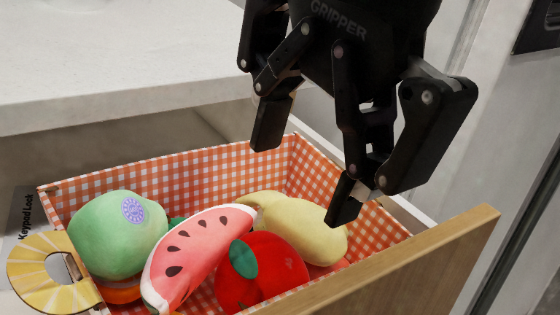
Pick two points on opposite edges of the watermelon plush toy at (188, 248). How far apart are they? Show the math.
Physical size ≈ 5.0 cm
Endpoints: (169, 230), (212, 270)
Size in pixels = √((212 − 169)² + (270 − 230)²) = 59 px
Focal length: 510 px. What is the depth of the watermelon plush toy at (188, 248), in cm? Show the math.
Distance from the camera = focal length × physical size ÷ size in pixels = 510 × 5.0 ÷ 59 = 43.2 cm
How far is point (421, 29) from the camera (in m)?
0.224
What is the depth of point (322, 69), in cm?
25.9
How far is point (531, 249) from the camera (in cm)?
100.5
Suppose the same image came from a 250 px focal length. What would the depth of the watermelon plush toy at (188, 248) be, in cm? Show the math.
Distance from the camera = focal length × physical size ÷ size in pixels = 250 × 5.0 ÷ 59 = 21.2 cm
